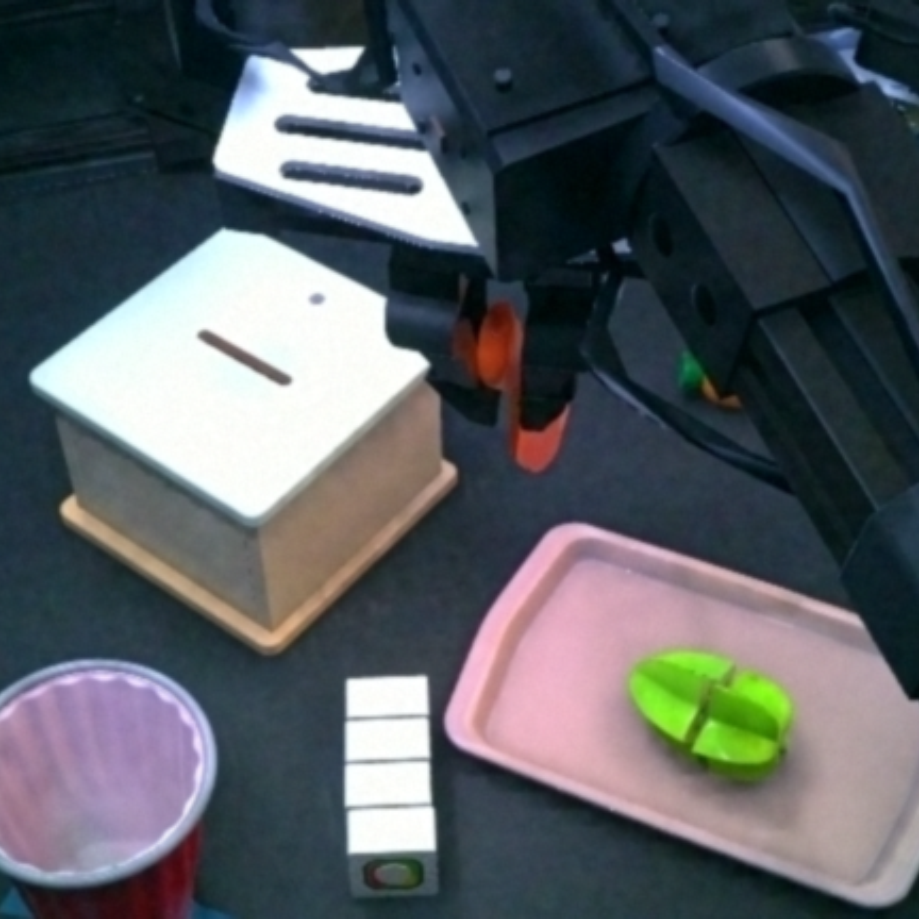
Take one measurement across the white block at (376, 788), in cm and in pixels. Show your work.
True size ≈ 3.7 cm
Opposite edges: (344, 790), (429, 786)
Size in the image = √((429 - 344)² + (790 - 786)²) = 85 px
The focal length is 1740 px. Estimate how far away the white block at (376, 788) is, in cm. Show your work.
Distance = focal length · true size / size in the image = 1740 · 3.7 / 85 = 75.7 cm
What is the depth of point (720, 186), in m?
0.278
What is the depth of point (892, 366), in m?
0.265
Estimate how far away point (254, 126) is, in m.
0.454
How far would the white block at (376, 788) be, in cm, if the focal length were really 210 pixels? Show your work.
Distance = focal length · true size / size in the image = 210 · 3.7 / 85 = 9.1 cm
